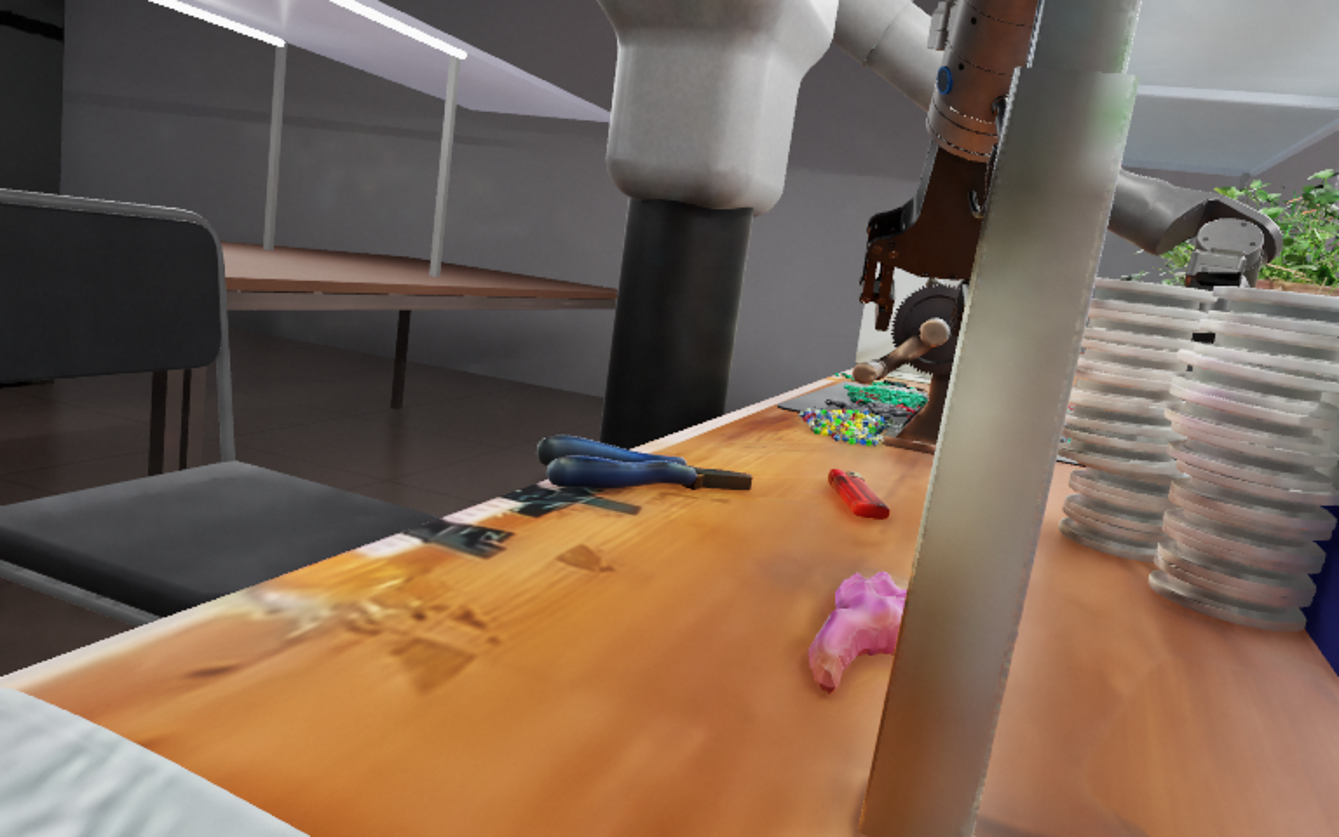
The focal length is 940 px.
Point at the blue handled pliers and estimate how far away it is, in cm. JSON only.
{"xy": [584, 462], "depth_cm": 50.4}
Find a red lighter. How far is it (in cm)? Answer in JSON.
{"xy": [851, 482], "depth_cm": 57.8}
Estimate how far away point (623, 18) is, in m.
0.86
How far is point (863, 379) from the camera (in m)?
0.71
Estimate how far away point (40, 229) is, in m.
1.19
